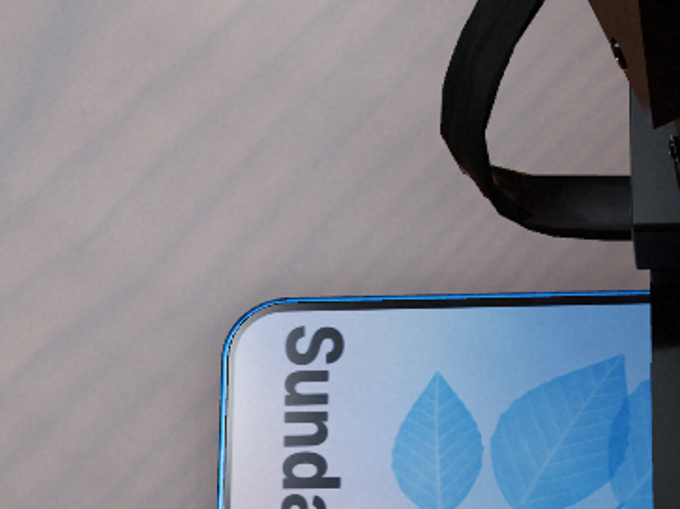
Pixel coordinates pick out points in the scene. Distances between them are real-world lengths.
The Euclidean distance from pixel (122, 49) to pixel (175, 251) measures 0.036 m.
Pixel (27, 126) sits 0.783 m from the camera.
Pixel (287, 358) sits 0.756 m from the camera.
